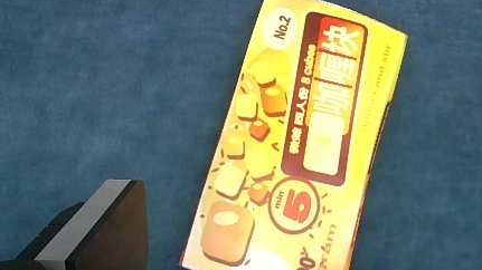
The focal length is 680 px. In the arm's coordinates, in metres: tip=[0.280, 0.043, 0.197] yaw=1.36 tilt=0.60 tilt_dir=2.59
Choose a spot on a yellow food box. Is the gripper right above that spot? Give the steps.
Yellow food box: at (320, 132)
Where the gripper would land: (257, 259)
Offset right in the picture ≈ 0.028 m
Offset up in the picture ≈ 0.063 m
Picture right, in the arm's axes = (cos(yaw), sin(yaw)) = (cos(1.36), sin(1.36)) = (0.209, 0.978)
Picture up, in the arm's axes = (-sin(yaw), cos(yaw)) = (-0.978, 0.209)
Move = offset right × picture right + offset up × picture up = 0.028 × (0.209, 0.978) + 0.063 × (-0.978, 0.209) = (-0.056, 0.041) m
New position = tip + move = (0.280, 0.043) + (-0.056, 0.041) = (0.224, 0.084) m
Length of the move = √((-0.056)² + 0.041²) = 0.069 m
Lined up (within 0.02 m)? 0.069 ≥ 0.02, so no
